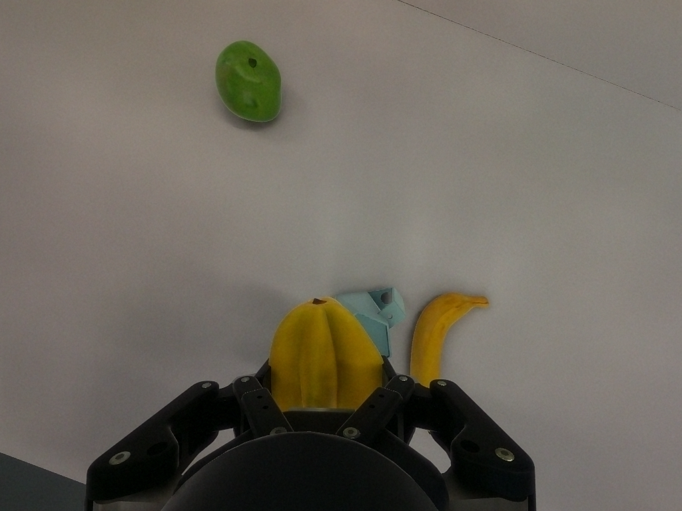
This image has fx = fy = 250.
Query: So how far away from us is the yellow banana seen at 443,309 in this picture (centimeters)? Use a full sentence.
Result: The photo places the yellow banana seen at 443,309 at a depth of 32.1 cm.
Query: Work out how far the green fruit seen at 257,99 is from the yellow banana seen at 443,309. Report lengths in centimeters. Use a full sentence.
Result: The real-world distance between the green fruit seen at 257,99 and the yellow banana seen at 443,309 is approximately 35.3 cm.
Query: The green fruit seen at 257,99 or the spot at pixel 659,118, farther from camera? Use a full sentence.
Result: Depth comparison of the green fruit seen at 257,99 and the spot at pixel 659,118: the farther is the spot at pixel 659,118.
